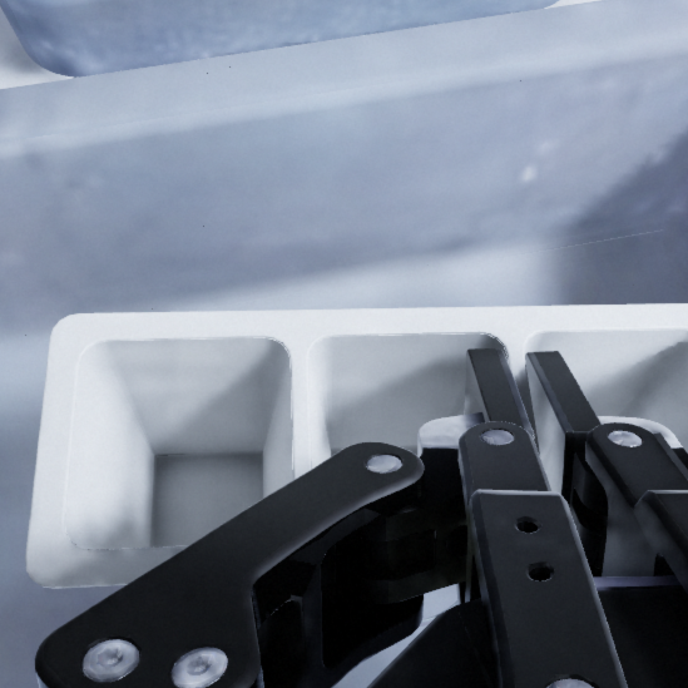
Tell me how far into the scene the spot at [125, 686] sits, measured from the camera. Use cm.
8.2 centimeters.
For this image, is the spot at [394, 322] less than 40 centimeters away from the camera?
Yes.
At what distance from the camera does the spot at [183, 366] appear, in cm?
17.0 centimeters.
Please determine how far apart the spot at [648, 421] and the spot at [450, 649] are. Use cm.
7.0 centimeters.
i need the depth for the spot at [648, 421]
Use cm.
14.1 centimeters.
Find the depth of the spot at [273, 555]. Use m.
0.099 meters.
